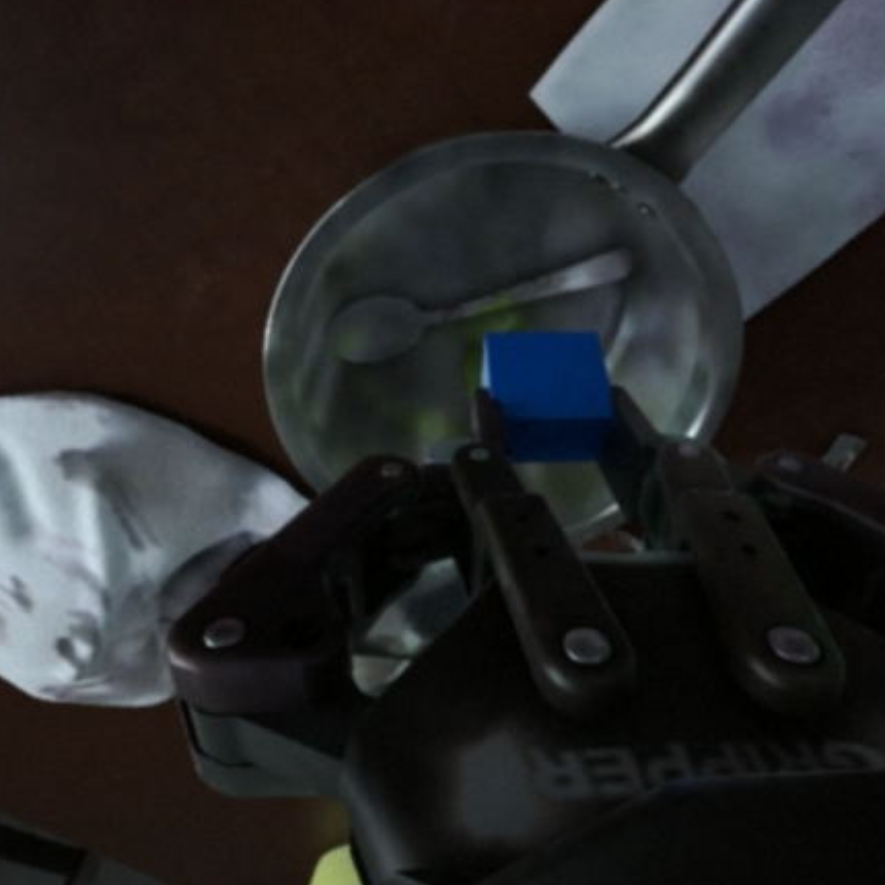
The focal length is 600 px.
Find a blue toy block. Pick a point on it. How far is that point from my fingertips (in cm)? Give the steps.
Where the fingertips would meet: at (545, 414), depth ≈ 17.1 cm
Blue toy block: at (575, 396), depth ≈ 15.7 cm
Forward = object depth - fingertip depth = 15.7 - 17.1 = -1.4 cm
Right of the fingertips ≈ 0.6 cm
Down from the fingertips ≈ -0.4 cm
Distance = √(forward² + right² + down²) = √((-1.4)² + 0.6² + (-0.4)²) = 1.6 cm
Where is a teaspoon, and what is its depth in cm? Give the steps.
Pixel: (348, 338)
Edges: (329, 340), (631, 264)
Size in pixels = √((631 - 329)² + (340 - 264)²) = 311 px
Actual size ≈ 13.1 cm
Depth = focal length · actual size / size in pixels = 600 · 13.1 / 311 = 25.3 cm
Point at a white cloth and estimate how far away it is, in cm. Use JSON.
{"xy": [3, 542], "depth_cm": 29.0}
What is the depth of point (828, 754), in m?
0.068
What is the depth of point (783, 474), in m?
0.117
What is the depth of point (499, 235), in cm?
24.6
